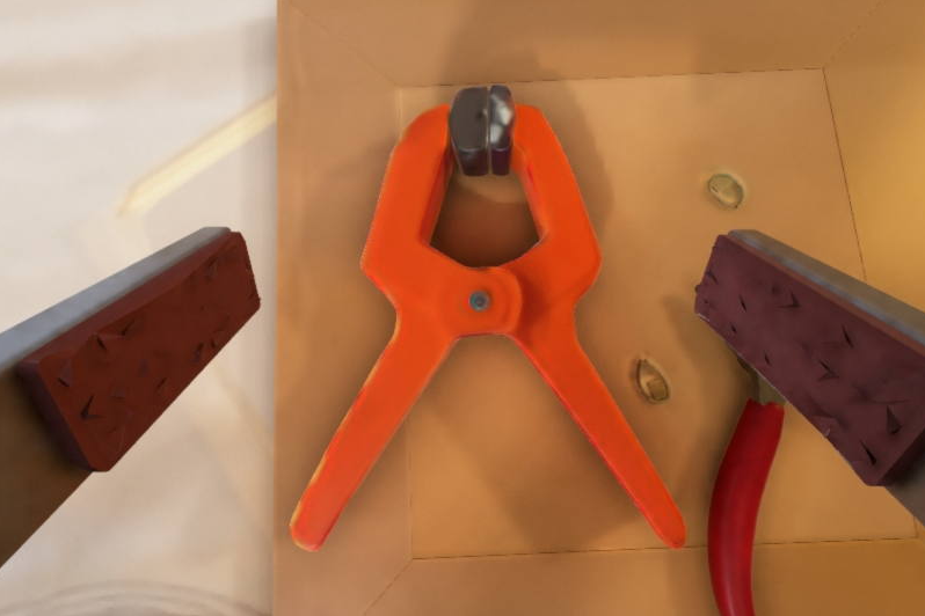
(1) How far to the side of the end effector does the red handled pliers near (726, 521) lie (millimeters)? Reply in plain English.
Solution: The side offset from the fingertips to the red handled pliers near (726, 521) works out to 82 millimeters right.
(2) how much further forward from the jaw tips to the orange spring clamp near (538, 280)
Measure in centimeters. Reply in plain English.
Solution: The axial distance from the jaws to the orange spring clamp near (538, 280) is 4.2 centimeters.
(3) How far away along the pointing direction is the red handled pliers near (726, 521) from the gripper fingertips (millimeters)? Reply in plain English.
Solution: Only counting the approach direction, the red handled pliers near (726, 521) is forward of the fingertip plane by 8 millimeters.
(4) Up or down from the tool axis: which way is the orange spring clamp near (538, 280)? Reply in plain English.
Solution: In the gripper's own frame, pointing straight at the orange spring clamp near (538, 280) requires the gripper to move down.
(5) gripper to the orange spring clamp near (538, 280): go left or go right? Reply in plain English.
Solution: With the gripper as reference, the orange spring clamp near (538, 280) sits to the right.
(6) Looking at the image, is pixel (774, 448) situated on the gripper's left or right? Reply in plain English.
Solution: In this image, pixel (774, 448) sits on the gripper's right.
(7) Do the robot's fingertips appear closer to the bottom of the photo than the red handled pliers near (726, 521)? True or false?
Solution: False.
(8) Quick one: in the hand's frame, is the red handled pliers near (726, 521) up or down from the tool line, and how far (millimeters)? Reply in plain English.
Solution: The up/down move of the end effector in its own frame that lines it up with the red handled pliers near (726, 521) is 92 millimeters down.
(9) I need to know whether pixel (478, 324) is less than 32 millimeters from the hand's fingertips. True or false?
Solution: False
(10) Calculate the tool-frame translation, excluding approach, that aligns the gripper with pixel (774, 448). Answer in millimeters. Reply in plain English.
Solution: The in-plane displacement from the gripper axis to pixel (774, 448) amounts to 99 millimeters right and 73 millimeters down.
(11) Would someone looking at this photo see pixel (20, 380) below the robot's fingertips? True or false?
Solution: True.
